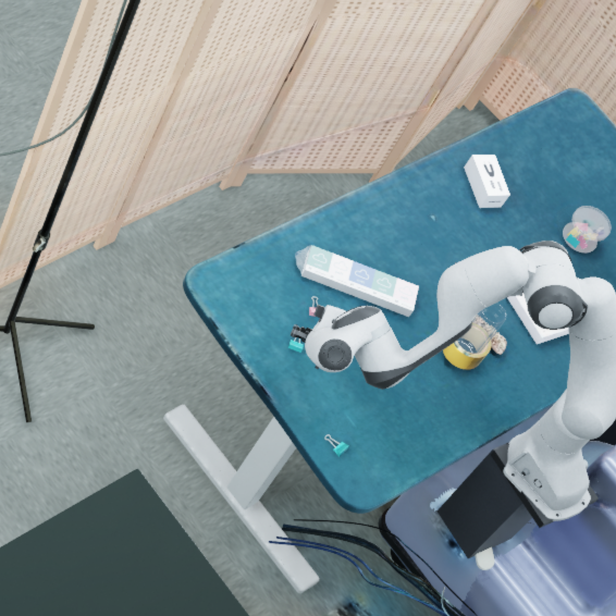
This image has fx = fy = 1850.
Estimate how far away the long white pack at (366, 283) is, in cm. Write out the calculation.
Real size ≈ 31.0 cm
Endpoints: (295, 256), (415, 302)
Size in pixels = √((415 - 295)² + (302 - 256)²) = 129 px
Depth = focal length · real size / size in pixels = 1850 · 31.0 / 129 = 444.6 cm
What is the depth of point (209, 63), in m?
4.685
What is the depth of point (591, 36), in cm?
537.4
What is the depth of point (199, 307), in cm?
432.6
